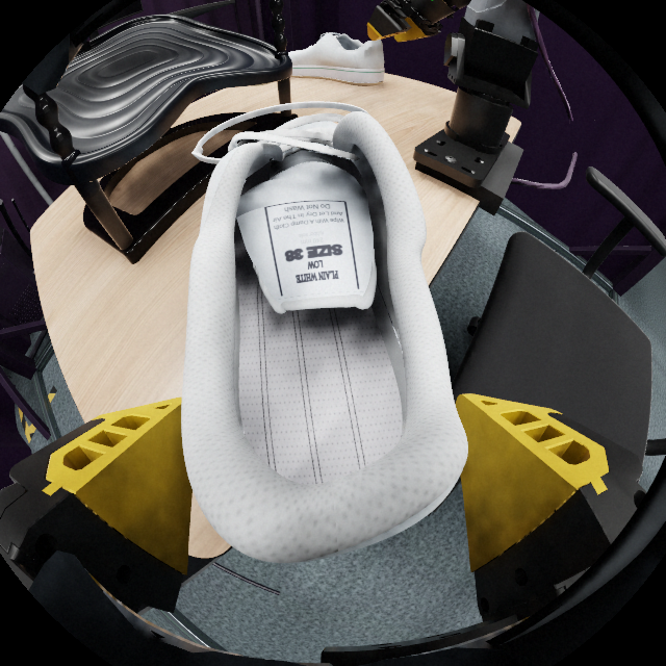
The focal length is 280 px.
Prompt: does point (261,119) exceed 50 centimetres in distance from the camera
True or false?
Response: false

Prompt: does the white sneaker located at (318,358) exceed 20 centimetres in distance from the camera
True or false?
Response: false

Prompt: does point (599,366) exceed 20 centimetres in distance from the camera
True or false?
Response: true

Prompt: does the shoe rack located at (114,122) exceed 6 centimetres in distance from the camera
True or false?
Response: true

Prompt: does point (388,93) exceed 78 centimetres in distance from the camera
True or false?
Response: false

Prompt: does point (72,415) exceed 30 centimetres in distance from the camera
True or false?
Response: true

